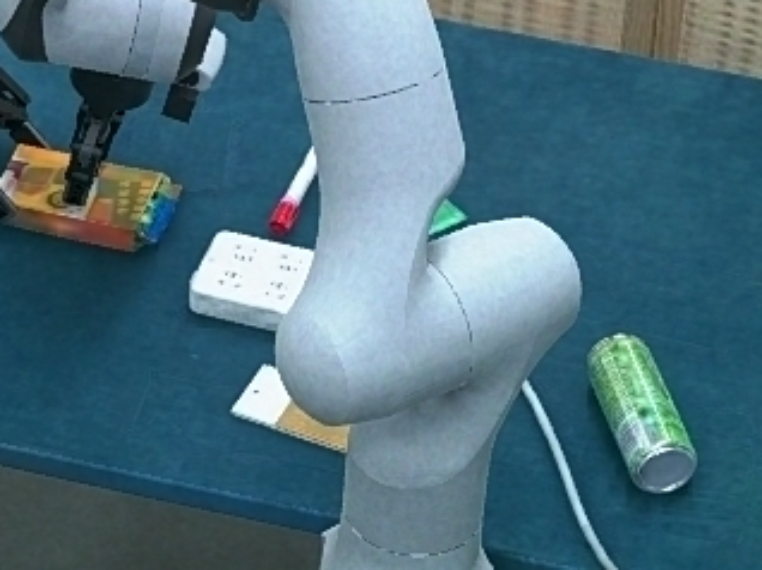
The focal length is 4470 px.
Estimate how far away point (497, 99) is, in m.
4.176
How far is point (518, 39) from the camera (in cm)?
425.2
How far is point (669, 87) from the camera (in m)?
4.193
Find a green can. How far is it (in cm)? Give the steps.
Pixel: (640, 384)
Endpoints: (611, 426), (672, 399)
Apparent span = sqrt((672 - 611)^2 + (426 - 399)^2) = 67 px
Real span: about 5.6 cm
Distance from the camera = focal length * real span / apparent span = 4470 * 5.6 / 67 = 373.6 cm
